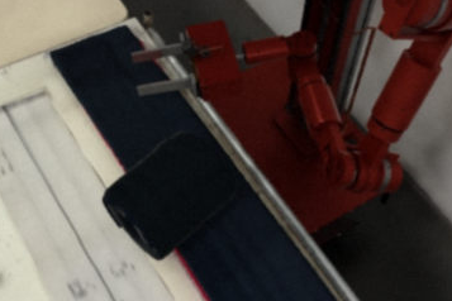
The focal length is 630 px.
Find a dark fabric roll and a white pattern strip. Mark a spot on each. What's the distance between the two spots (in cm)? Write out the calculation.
Dark fabric roll: at (153, 190), depth ≈ 91.8 cm
White pattern strip: at (31, 182), depth ≈ 108.0 cm
Gap across the image ≈ 23.8 cm
Depth gap = 108.0 - 91.8 = 16.2 cm
Total distance = sqrt(gap across the image^2 + depth gap^2) = sqrt(23.8^2 + 16.2^2) = 28.8 cm
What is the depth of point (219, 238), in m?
1.021
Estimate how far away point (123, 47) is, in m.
1.258
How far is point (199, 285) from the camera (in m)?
0.990
